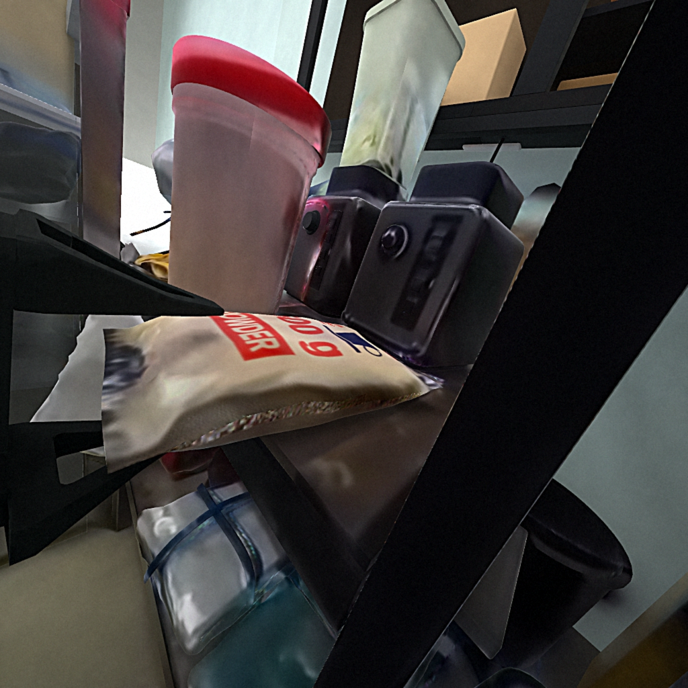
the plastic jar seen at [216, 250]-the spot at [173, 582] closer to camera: plastic jar seen at [216, 250]
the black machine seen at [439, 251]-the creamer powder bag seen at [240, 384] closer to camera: creamer powder bag
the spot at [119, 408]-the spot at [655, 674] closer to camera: spot at [119, 408]
